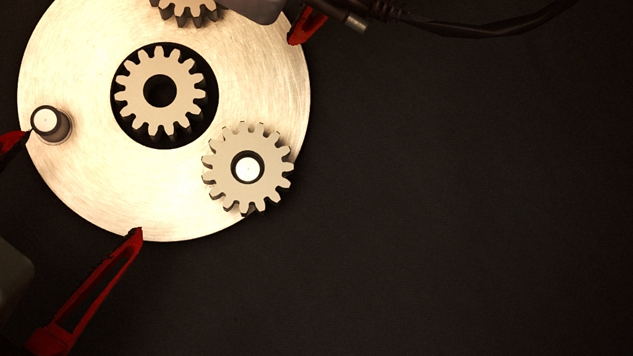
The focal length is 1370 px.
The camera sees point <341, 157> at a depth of 0.652 metres.
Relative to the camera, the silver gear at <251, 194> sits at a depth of 0.615 metres.
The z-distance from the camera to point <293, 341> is 0.644 metres.
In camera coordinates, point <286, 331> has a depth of 0.644 metres.
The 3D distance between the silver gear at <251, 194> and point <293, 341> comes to 0.077 metres.
